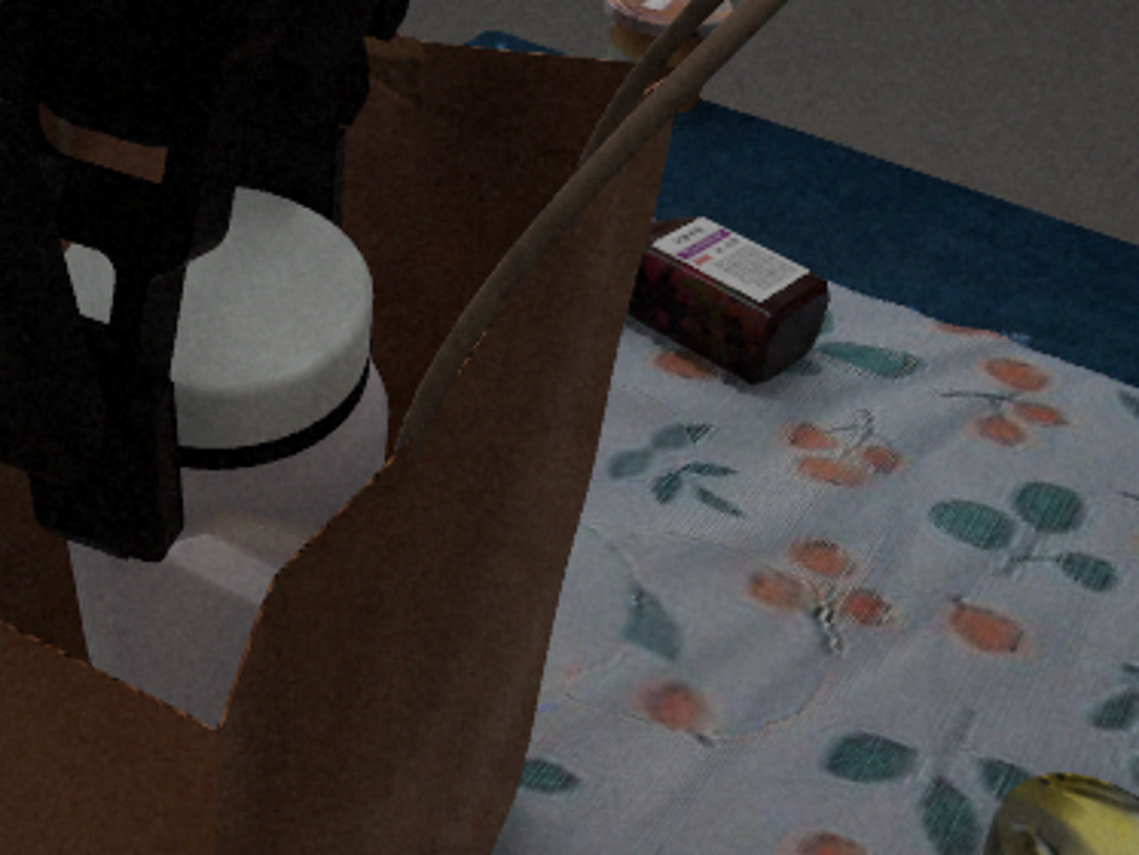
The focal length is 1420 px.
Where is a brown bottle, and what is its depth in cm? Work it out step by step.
Location: (764, 291)
Edge pixels: (696, 355), (753, 241)
Apparent size = √((753 - 696)² + (355 - 241)²) = 127 px
Physical size ≈ 6.2 cm
Depth = focal length · physical size / apparent size = 1420 · 6.2 / 127 = 69.3 cm
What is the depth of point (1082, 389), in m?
0.68
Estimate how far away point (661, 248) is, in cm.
66.3
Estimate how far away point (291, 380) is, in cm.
21.9
